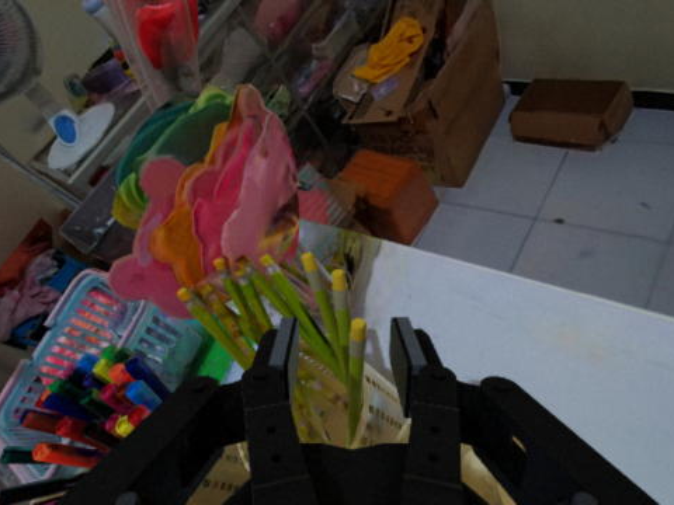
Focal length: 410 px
Question: If I drew a straight line from the light blue pink basket at x=11, y=399 to the point at x=430, y=414, how long would it be? [centimeters] Reply in plain English.
Answer: Close to 40.7 centimetres.

Question: For this image, determine the depth of the yellow-green stick at x=358, y=372. [centimeters] Reply in plain English.
Answer: Around 18.7 centimetres.

Question: Tell me the distance from the camera to the light blue pink basket at x=11, y=399. [centimeters] Reply in plain English.
Answer: Estimated at 35.8 centimetres.

Question: what depth is the point at x=330, y=452 at
[centimeters] Reply in plain English.
Answer: Roughly 10.5 centimetres from the viewpoint.

Question: what is distance of the point at x=30, y=394 to the camera
[centimeters] Reply in plain English.
Answer: I'd say 36.8 centimetres.

Question: Tell me the distance from the camera to the point at x=430, y=414. [centimeters] Reply in plain English.
Answer: It's roughly 10.8 centimetres from the lens.

Question: the depth at the point at x=146, y=504? [centimeters] Reply in plain English.
Answer: Its depth is about 9.7 centimetres.

